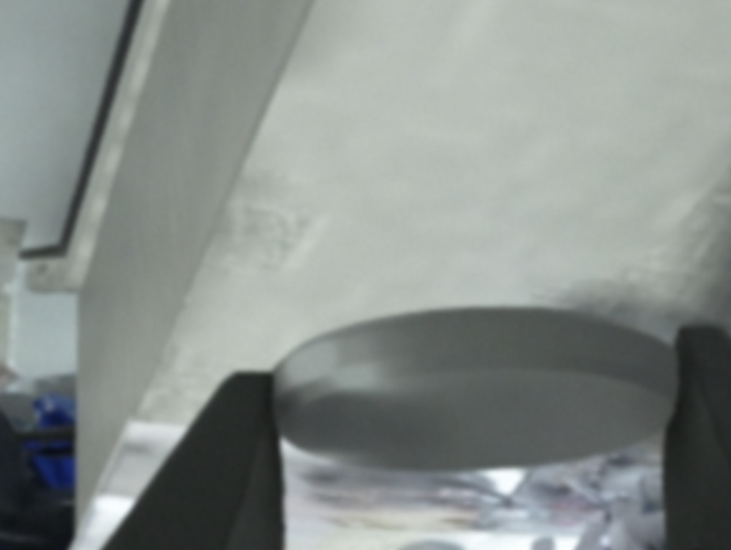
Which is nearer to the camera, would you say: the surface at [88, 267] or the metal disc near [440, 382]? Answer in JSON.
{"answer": "metal disc near [440, 382]"}
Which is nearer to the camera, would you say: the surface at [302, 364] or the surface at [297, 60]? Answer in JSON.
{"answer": "surface at [302, 364]"}
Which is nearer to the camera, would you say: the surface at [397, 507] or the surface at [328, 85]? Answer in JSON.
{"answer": "surface at [328, 85]"}
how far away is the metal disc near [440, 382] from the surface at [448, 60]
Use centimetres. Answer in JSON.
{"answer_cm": 14.7}
